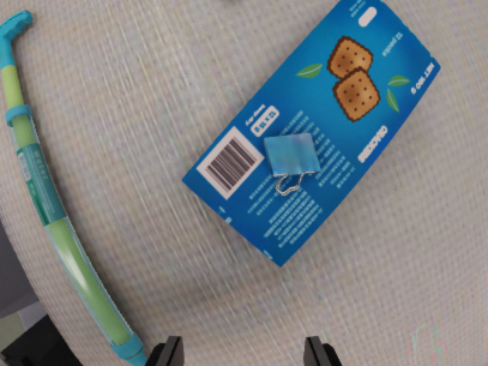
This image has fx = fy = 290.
the blue binder clip forward offset from fingertips along the gripper's pointing direction ... 47 mm
required lateral move for the blue cookie box at (320, 87) ... right
gripper move to the spot at (485, 233) (L/R, U/D, F/B) ... 282 mm right, 19 mm up and 113 mm forward
the blue binder clip side relative to gripper (left/right) ... right
TCP approach offset of the blue cookie box at (320, 87) ... 52 mm
the spot at (422, 322) from gripper fingertips ... 250 mm
